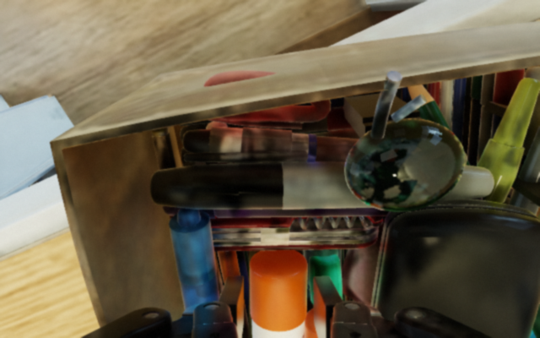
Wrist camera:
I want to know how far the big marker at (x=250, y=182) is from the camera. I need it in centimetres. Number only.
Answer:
14
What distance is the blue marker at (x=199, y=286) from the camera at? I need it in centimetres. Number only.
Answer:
16
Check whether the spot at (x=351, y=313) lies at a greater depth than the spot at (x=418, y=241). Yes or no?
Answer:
no
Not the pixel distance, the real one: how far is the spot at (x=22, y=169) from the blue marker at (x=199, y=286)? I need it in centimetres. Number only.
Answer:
75
